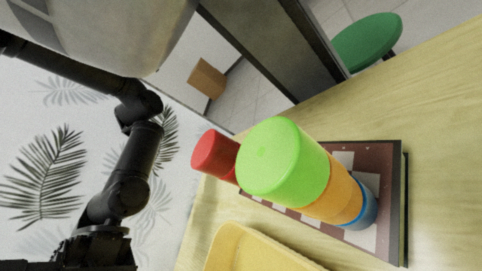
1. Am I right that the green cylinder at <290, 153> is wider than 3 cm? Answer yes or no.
Yes
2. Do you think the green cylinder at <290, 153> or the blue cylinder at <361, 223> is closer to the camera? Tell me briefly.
The green cylinder is the nearer one.
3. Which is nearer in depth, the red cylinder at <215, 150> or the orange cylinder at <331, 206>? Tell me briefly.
The orange cylinder, it seems.
